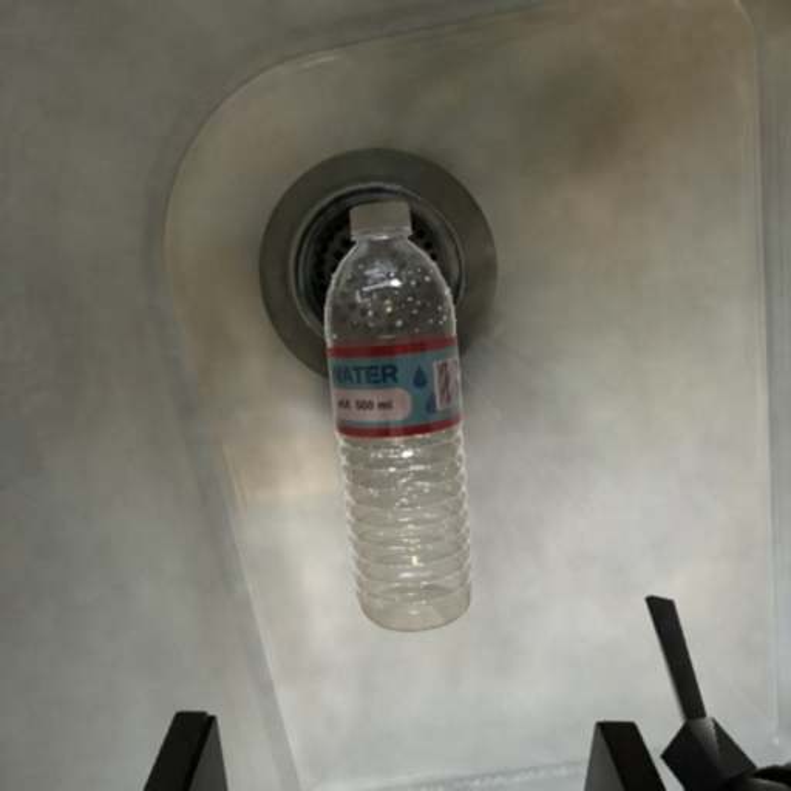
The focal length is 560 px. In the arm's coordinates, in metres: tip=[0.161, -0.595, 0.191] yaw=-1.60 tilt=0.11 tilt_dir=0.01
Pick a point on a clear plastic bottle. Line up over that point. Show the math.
Clear plastic bottle: at (419, 461)
Going straight down, the gripper lands at: (398, 459)
Error right in the picture ≈ 0.009 m
Error up in the picture ≈ -0.002 m
Picture right, in the arm's axes = (cos(yaw), sin(yaw)) = (cos(-1.60), sin(-1.60)) = (-0.029, -1.000)
Picture up, in the arm's axes = (-sin(yaw), cos(yaw)) = (1.000, -0.029)
Move = error right * picture right + error up * picture up = 0.009 * (-0.029, -1.000) + (-0.002) * (1.000, -0.029) = (-0.002, -0.009) m
Goal = tip + move = (0.161, -0.595) + (-0.002, -0.009) = (0.159, -0.604) m
Distance to move = sqrt((-0.002)^2 + (-0.009)^2) = 0.009 m
Lined up to begin with (within 0.02 m)? 0.009 < 0.02, so yes
